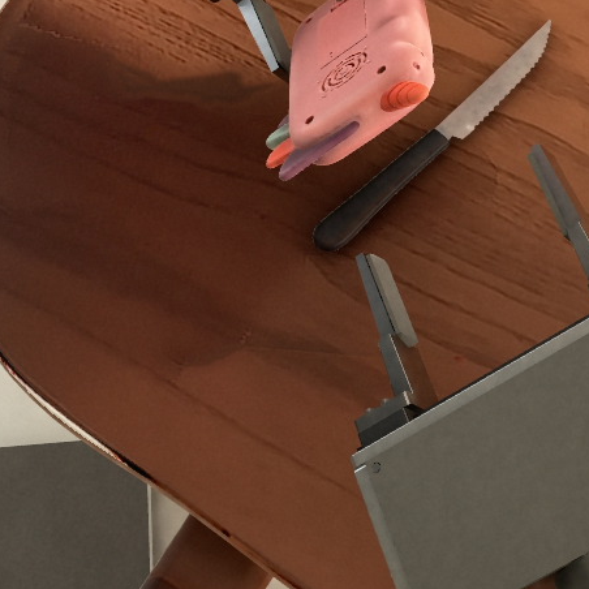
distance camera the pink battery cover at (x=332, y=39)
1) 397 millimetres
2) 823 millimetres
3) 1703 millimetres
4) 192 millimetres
2) 823 millimetres
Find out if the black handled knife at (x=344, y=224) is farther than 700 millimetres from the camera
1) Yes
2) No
1) Yes
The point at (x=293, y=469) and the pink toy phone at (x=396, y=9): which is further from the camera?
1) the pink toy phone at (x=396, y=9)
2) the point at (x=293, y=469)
2) the point at (x=293, y=469)
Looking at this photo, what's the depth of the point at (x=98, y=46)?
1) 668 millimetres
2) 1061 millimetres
2) 1061 millimetres
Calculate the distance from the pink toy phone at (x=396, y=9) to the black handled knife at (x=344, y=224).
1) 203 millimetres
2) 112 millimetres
1) 203 millimetres
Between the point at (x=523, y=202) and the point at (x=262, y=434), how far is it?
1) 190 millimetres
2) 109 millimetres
1) 190 millimetres
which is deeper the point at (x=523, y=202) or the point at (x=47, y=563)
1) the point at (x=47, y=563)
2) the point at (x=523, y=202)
1) the point at (x=47, y=563)
